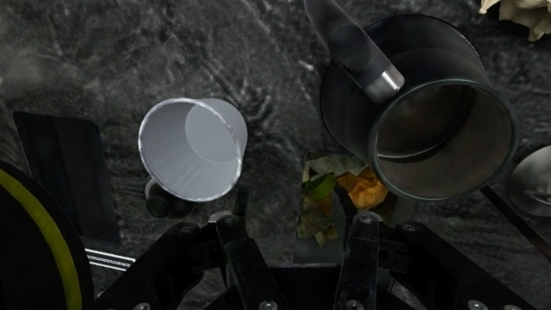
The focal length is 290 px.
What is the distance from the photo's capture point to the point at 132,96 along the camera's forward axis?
38.1 centimetres

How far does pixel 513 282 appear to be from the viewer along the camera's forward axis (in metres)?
0.379

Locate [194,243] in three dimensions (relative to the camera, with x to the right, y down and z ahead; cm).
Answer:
(-3.5, 3.8, 12.6)

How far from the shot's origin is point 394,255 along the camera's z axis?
132mm

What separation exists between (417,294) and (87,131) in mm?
811

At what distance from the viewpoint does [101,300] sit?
0.092m

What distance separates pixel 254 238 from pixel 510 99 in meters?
0.355

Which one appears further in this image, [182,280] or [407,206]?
[407,206]

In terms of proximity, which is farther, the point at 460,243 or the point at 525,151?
the point at 460,243

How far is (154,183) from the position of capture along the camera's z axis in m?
0.409

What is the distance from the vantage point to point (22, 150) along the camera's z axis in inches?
17.97

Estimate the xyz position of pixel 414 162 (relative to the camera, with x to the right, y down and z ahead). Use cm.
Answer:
(13.9, 0.7, 29.1)

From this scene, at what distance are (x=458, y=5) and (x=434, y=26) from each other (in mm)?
57

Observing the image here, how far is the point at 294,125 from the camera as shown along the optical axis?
35.4cm

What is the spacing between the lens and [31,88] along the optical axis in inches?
16.03

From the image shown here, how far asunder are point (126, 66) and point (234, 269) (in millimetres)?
352

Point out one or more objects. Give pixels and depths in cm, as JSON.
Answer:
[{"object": "translucent plastic tub", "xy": [176, 148], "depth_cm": 36.8}, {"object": "black gooseneck kettle", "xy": [424, 118], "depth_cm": 29.4}]

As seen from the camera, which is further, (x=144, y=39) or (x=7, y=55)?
(x=7, y=55)
